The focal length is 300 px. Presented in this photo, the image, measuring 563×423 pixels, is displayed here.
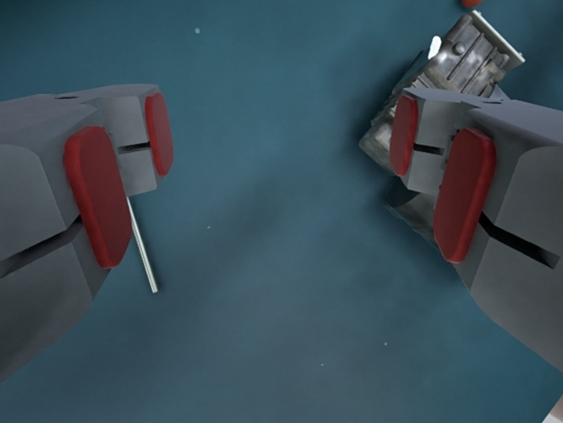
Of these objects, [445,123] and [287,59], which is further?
[287,59]

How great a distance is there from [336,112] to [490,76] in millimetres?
130

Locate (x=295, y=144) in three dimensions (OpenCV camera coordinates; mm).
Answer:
(14, -65, 284)

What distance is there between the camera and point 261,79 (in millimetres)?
281

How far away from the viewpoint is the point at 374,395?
28.9 centimetres

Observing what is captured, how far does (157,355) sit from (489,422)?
1.116ft

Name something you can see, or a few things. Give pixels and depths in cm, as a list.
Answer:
- thin metal rod (141, 240): 25.5 cm

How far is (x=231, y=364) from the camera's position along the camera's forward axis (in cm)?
26.9

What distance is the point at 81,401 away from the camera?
25.0 cm

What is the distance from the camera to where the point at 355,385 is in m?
0.287

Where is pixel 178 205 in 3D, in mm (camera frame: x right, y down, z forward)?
(-89, -6, 266)

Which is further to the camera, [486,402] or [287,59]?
[486,402]

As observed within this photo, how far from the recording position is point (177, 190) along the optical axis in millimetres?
266

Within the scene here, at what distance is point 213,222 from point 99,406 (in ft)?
0.566

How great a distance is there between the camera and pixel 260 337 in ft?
0.898

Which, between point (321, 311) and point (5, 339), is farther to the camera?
point (321, 311)

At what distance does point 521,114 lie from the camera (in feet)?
0.222

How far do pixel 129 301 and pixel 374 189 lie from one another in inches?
9.60
